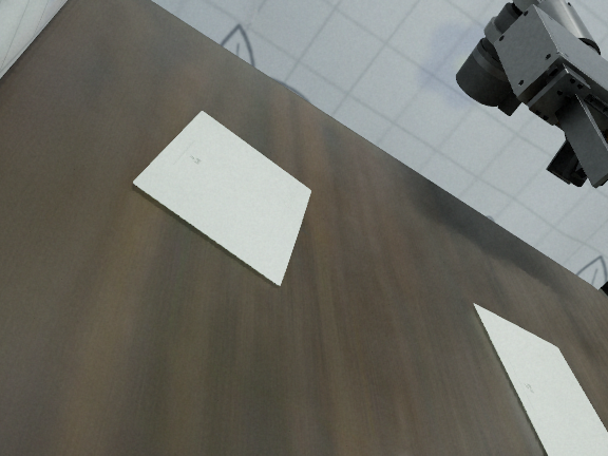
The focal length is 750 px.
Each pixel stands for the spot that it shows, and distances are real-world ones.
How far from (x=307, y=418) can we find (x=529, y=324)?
1.033 ft

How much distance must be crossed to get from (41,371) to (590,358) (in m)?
0.488

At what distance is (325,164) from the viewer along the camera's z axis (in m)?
0.585

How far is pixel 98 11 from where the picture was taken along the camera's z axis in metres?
0.539

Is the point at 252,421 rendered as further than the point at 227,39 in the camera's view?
No

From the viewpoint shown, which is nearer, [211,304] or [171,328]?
[171,328]

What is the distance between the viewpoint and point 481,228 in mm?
711

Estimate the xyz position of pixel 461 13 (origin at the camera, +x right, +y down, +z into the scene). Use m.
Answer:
(0.183, -0.248, 0.873)

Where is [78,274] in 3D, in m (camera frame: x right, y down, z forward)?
(-0.092, 0.019, 0.308)

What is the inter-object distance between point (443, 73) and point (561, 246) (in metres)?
0.327

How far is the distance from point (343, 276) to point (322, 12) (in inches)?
19.31

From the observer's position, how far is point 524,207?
103.7 centimetres

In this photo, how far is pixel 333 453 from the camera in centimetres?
32.1

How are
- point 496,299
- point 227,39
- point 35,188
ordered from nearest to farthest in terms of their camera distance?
point 35,188
point 496,299
point 227,39

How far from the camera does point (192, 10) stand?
2.799 ft

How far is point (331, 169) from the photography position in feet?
1.918

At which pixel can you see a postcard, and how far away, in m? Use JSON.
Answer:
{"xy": [196, 181], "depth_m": 0.426}

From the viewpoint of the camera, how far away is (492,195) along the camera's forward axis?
1.019m
